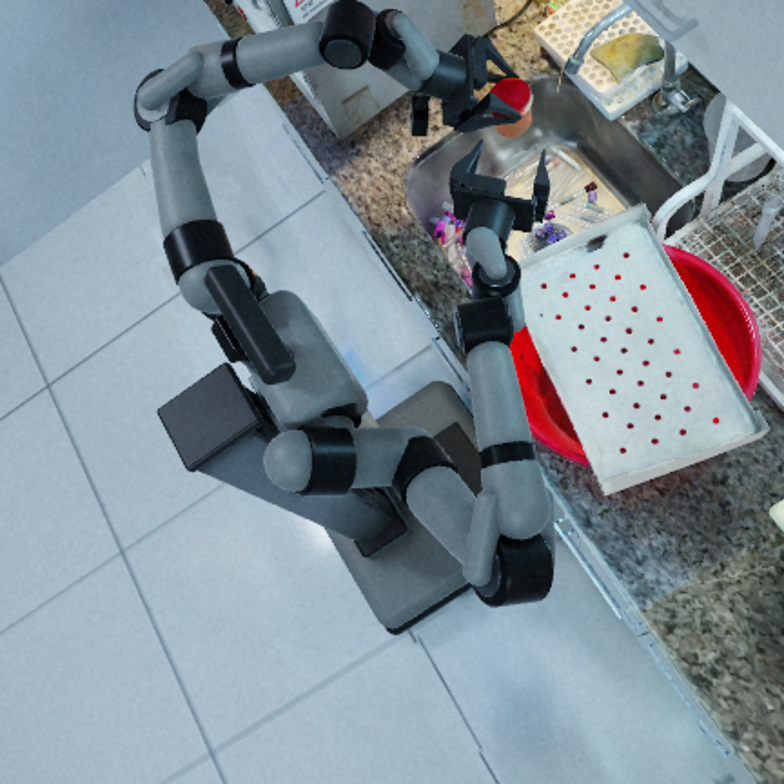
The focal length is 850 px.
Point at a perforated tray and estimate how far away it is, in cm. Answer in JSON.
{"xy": [558, 354], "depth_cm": 119.4}
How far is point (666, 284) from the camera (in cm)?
117.4
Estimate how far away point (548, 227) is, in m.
1.60
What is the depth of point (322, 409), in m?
1.12
